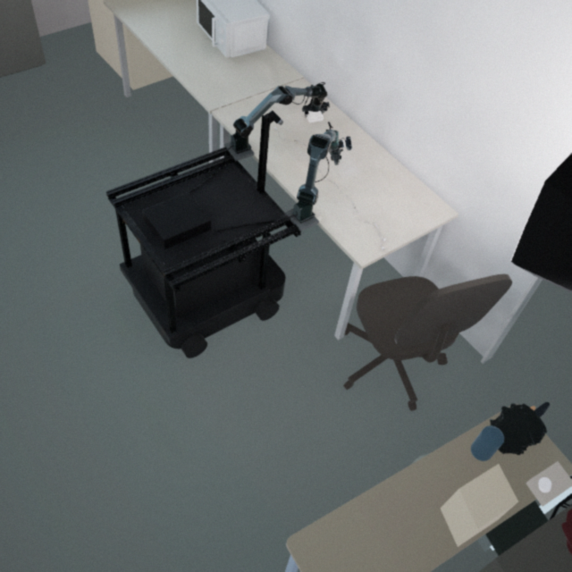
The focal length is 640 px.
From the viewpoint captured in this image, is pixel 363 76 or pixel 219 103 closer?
pixel 363 76

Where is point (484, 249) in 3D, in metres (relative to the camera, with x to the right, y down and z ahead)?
(1.054, -0.192, 3.405)

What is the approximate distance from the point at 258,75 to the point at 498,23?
1.706 metres

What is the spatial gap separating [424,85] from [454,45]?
30.0 centimetres

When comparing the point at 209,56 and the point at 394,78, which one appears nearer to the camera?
the point at 394,78

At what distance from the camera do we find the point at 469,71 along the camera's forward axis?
298.4 cm

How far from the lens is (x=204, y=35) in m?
4.277

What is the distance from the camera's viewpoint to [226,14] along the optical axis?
3978 mm

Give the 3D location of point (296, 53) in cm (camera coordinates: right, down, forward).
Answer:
(6.5, -146.6, 404.7)

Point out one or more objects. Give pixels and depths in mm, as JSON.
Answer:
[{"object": "office chair", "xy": [401, 312], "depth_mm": 3353}]

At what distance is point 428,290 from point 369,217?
1.673ft

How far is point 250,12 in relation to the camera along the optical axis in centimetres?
402.1

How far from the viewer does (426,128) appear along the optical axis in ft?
11.071

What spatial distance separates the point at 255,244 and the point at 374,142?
1.089 metres

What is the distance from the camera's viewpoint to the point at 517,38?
106.31 inches

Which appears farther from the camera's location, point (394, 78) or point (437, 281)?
point (437, 281)

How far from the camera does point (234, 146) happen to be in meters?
3.529

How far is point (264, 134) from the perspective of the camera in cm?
311.7
